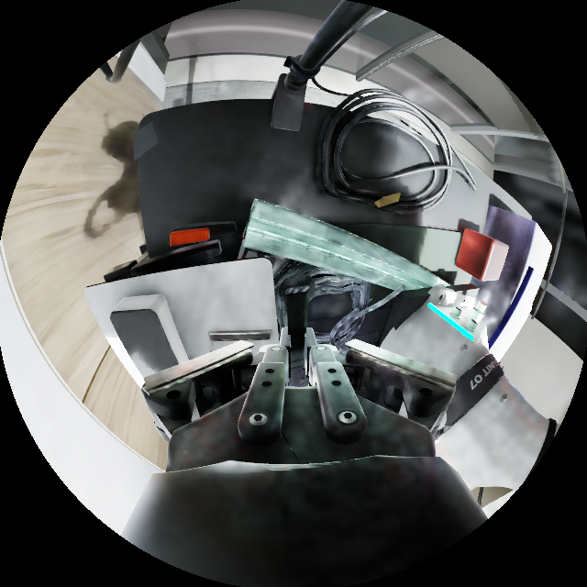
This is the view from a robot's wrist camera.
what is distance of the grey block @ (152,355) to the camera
Close to 5.8 in.

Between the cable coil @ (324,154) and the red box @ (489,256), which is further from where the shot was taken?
The red box is further.

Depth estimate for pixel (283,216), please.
6.0 in or so.

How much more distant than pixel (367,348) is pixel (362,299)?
5.7 in, approximately.

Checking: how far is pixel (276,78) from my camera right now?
I'd say 25.6 in.

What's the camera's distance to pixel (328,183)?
7.2 in, roughly.

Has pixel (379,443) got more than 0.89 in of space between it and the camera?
Yes.

